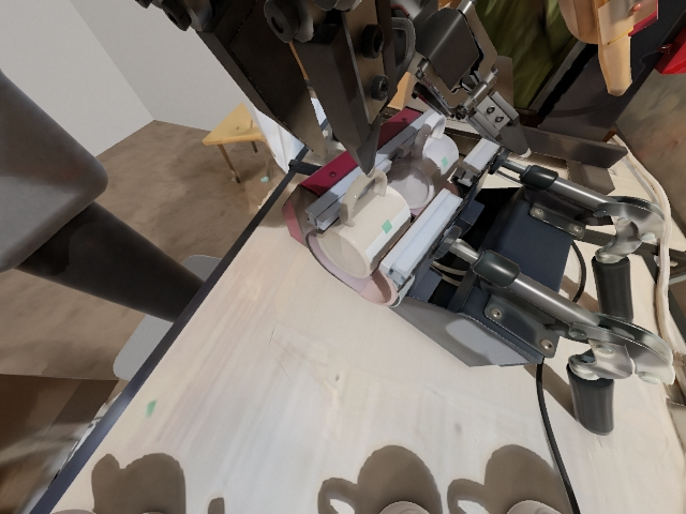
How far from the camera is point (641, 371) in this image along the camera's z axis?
14.7 centimetres

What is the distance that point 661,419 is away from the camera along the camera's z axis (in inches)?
9.53

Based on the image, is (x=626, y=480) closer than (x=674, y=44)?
Yes

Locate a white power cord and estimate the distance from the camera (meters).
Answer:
(662, 197), 0.423 meters

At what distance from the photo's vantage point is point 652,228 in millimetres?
205

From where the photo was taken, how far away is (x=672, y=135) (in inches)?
18.72

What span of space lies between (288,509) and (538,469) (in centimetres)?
26.4

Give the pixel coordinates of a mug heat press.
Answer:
(485, 269)

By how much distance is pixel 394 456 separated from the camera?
0.22m

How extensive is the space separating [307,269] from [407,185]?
8.17 inches

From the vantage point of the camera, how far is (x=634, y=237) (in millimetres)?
219

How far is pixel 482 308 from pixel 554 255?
11.9 centimetres

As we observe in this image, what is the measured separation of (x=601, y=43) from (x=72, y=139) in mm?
670

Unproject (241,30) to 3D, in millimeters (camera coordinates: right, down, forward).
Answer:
(-29, -65, 59)

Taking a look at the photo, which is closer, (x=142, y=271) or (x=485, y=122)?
(x=485, y=122)

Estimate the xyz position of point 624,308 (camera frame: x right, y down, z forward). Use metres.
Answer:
(0.370, 0.068, 0.267)

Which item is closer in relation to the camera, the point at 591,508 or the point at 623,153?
the point at 591,508

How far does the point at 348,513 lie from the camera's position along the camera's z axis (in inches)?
7.85

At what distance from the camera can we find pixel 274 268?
0.34 metres
